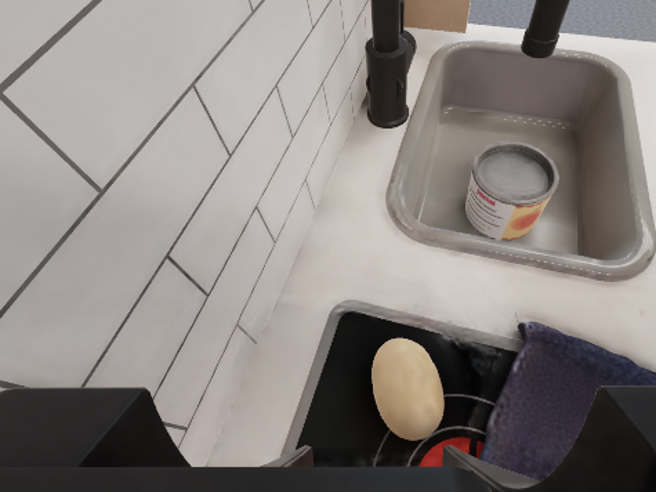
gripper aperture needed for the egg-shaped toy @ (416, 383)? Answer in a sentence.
In reality, the egg-shaped toy @ (416, 383) is 1.3 in wide.
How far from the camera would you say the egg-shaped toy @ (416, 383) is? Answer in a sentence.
From the viewpoint of this photo, the egg-shaped toy @ (416, 383) is 7.0 in away.
